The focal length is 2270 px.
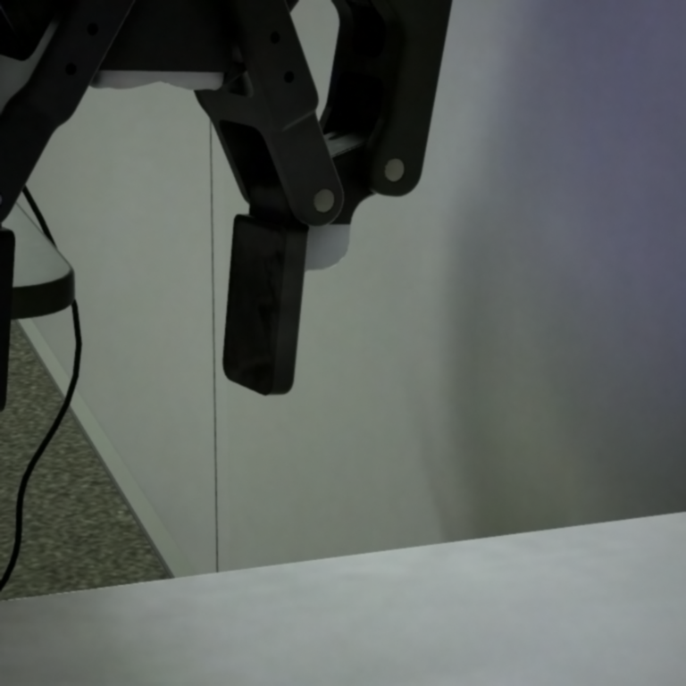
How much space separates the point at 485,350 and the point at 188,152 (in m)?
0.758

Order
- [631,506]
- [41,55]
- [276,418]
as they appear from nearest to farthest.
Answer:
[41,55], [631,506], [276,418]

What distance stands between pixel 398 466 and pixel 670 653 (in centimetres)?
85.1

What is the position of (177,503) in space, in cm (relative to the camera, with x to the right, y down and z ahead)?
(-17.2, 16.7, 236.4)

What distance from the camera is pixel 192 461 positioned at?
228.1cm

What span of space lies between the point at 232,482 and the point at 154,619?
1.297 meters

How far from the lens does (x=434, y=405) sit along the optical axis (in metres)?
1.579

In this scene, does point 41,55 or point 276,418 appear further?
point 276,418

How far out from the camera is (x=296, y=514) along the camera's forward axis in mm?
1940

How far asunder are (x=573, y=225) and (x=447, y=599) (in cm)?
49.9

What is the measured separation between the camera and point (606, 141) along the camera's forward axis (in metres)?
1.265

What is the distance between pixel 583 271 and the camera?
131.2cm

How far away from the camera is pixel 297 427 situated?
1.908 meters

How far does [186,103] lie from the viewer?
2.160m

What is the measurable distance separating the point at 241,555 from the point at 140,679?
4.392 feet

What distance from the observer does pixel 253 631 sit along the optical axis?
0.832 meters

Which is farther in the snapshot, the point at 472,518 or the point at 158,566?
the point at 158,566

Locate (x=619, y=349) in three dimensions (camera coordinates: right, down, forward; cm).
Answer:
(15.5, 0.4, 127.6)

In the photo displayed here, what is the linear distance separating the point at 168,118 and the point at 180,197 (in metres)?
0.082

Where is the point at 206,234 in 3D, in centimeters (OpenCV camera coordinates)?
(-12.8, -10.2, 213.5)

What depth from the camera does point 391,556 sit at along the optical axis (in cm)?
89.5

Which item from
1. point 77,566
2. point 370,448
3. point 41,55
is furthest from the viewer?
point 77,566

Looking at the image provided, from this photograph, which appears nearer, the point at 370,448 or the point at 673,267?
the point at 673,267
